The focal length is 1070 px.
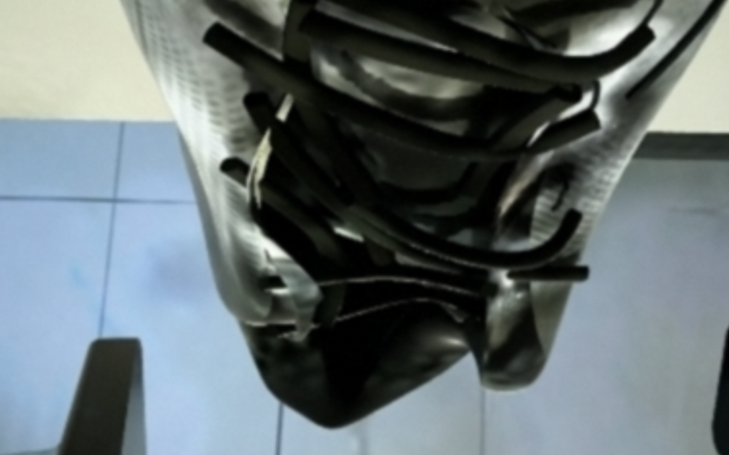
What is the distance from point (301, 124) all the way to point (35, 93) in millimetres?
240

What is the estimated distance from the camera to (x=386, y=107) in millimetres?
161

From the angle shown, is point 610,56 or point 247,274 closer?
point 610,56

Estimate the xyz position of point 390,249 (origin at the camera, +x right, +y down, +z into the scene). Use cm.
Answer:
(0.4, 0.4, 18.5)

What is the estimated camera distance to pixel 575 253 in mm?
188

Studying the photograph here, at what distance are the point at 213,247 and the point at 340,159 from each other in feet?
0.235

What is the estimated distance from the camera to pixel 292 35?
0.490 ft

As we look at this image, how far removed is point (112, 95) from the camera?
0.379m

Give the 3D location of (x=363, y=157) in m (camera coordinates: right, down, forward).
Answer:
(0.000, -0.011, 0.169)

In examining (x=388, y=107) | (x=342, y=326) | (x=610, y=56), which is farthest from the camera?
(x=342, y=326)

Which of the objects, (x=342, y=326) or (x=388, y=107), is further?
(x=342, y=326)

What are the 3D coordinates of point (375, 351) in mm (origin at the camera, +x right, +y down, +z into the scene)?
(3, 34, 297)

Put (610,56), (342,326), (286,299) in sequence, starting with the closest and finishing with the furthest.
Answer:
(610,56), (286,299), (342,326)

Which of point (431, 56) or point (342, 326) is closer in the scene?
point (431, 56)

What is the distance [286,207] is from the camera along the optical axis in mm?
175

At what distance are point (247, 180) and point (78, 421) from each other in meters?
0.053

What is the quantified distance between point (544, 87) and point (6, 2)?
0.210 metres

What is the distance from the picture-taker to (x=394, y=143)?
0.166 meters

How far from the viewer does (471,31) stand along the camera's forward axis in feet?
0.456

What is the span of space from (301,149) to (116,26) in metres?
0.172

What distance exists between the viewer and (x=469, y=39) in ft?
0.456

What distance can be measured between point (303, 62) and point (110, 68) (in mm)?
216

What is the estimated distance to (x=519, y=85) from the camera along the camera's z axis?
0.473 feet
